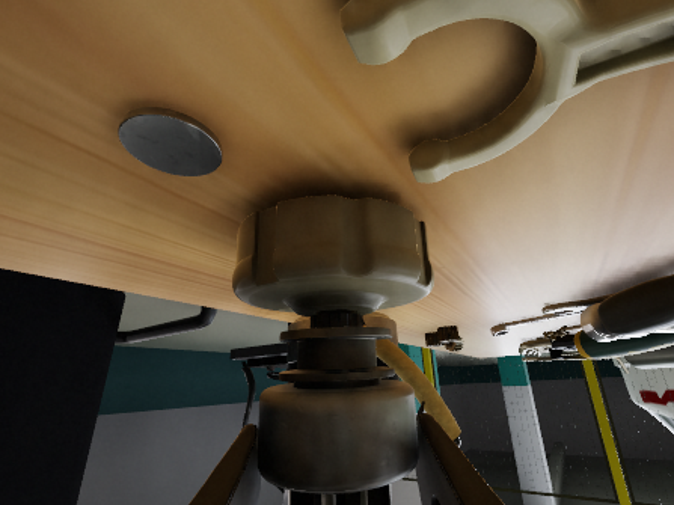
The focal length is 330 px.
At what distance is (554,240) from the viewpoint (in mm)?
118

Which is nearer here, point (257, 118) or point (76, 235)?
point (257, 118)

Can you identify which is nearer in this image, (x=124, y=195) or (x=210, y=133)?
(x=210, y=133)

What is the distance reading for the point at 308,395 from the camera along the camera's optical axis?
7.4cm

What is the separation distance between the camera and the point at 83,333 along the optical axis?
2.621 ft

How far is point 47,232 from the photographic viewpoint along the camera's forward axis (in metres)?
0.104

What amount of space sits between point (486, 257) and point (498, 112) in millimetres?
82

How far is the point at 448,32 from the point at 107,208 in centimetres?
9.0

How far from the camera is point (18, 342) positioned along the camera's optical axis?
27.85 inches

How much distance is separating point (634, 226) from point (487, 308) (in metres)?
0.128

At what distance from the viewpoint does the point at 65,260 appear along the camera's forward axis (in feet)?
0.407

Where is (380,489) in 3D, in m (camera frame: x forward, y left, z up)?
(0.079, -0.011, -0.060)

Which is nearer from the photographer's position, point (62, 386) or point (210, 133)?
point (210, 133)

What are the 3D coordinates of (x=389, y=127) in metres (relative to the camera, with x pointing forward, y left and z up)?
(0.066, -0.011, 0.024)

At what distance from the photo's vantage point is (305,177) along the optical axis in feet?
0.263

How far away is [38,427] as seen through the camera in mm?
706

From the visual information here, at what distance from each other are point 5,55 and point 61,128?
0.015m
